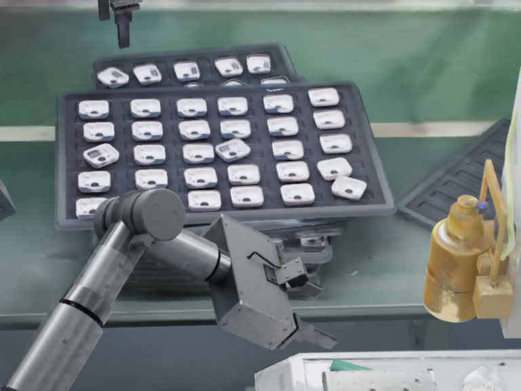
the white component at pixel (346, 184) broader than 0.099 m
Yes or no?
no
Tell me the distance between the camera and the white component at pixel (346, 184). Use m.
~1.79 m
